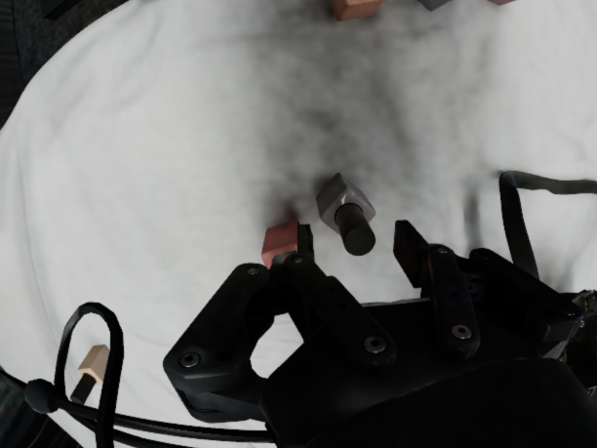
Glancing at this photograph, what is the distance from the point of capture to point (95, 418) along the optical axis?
90mm

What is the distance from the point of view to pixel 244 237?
0.24 meters

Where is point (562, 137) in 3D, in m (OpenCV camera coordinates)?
(0.246, -0.081, 0.209)

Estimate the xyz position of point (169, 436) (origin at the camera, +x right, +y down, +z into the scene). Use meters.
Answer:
(-0.200, 0.329, 0.374)

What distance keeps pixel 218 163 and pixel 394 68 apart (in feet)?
0.48

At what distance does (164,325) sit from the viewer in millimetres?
277

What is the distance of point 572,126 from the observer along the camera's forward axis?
20.3cm

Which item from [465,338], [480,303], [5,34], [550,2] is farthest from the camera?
[5,34]

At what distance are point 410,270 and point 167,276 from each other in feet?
0.68

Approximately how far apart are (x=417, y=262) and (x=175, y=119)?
18.7 centimetres

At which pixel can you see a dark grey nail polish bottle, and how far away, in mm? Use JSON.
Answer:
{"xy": [328, 210], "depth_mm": 190}

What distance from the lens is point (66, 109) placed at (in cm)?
19.4

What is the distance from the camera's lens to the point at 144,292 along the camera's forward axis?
0.869 feet

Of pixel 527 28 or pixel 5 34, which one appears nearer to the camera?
pixel 527 28

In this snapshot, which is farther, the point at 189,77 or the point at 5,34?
the point at 5,34

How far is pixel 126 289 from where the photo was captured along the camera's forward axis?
0.26 metres

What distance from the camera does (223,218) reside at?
0.24 meters
